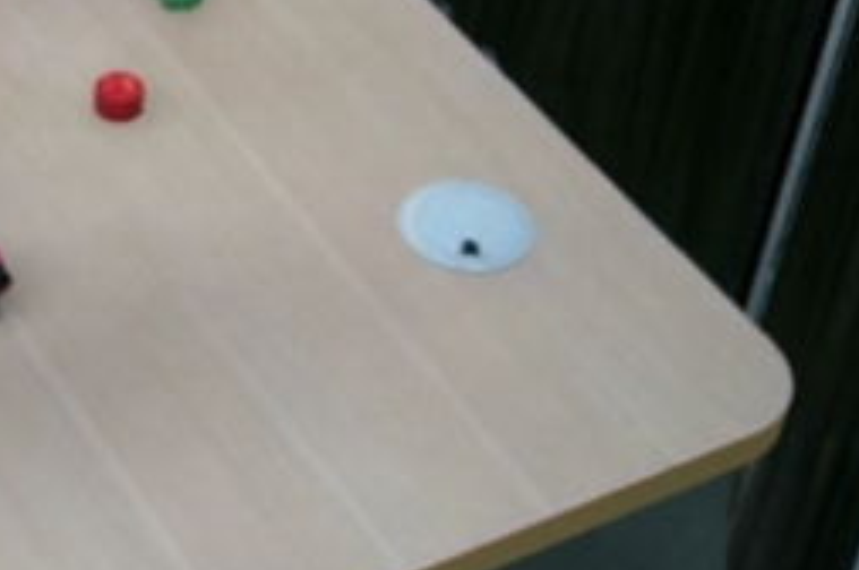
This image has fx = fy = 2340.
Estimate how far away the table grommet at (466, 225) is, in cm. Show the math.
True size ≈ 7.0 cm
Endpoints: (404, 225), (528, 225)
Size in pixels = 528 - 404 = 124 px
Distance = focal length * true size / size in pixels = 2340 * 7.0 / 124 = 132.1 cm
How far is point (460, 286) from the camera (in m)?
1.268
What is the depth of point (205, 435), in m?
1.169
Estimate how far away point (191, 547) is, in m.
1.112
